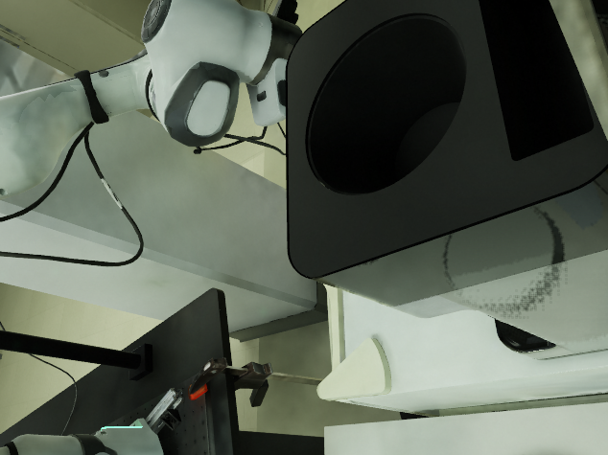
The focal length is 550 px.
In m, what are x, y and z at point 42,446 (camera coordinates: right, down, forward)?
(-0.394, 0.331, 0.807)

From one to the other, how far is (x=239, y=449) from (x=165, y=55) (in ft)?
2.041

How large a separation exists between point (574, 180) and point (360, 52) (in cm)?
18.8

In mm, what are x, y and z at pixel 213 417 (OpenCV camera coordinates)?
(-157, 329, 934)

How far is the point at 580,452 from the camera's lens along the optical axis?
63.1cm

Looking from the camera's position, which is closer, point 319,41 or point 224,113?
point 319,41

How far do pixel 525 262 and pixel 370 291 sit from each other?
3.69 inches

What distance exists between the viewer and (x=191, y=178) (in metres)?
1.603

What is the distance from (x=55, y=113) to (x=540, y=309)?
571 mm

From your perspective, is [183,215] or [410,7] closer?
[410,7]

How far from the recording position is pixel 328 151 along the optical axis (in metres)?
0.384

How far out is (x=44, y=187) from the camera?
125.9 centimetres

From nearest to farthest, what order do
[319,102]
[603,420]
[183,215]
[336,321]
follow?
[319,102]
[603,420]
[336,321]
[183,215]

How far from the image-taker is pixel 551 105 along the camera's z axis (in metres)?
0.343

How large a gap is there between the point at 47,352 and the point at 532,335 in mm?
836

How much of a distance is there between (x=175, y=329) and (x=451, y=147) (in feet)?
2.975

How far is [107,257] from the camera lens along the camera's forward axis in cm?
141.4

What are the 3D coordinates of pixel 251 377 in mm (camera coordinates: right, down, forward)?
(-94, 270, 971)

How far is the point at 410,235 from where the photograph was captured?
0.291 m

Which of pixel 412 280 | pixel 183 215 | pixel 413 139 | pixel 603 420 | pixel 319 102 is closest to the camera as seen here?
pixel 412 280

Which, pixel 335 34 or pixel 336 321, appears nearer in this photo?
pixel 335 34

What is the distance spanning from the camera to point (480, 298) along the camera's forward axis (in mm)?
369

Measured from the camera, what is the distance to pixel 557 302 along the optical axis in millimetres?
381
